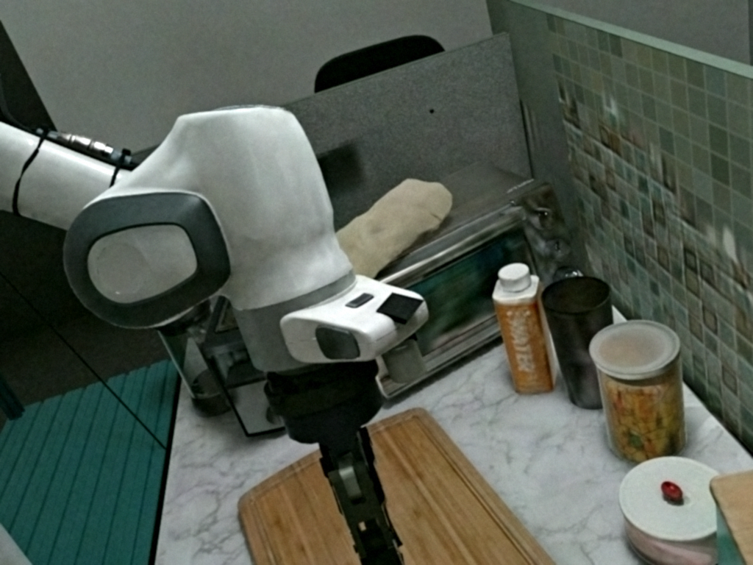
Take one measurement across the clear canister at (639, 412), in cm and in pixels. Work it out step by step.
Physical size: about 9.1 cm
Opposite edges: (605, 417), (684, 406)
Apparent size = sqrt((684 - 605)^2 + (417 - 406)^2) = 80 px
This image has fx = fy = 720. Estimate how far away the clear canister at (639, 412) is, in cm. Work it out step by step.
Depth = focal length * physical size / apparent size = 720 * 9.1 / 80 = 81.9 cm
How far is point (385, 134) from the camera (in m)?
1.337
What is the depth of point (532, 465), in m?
0.939
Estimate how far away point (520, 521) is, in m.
0.869
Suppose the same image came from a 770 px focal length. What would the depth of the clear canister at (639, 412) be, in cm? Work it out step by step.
Depth = focal length * physical size / apparent size = 770 * 9.1 / 80 = 87.6 cm
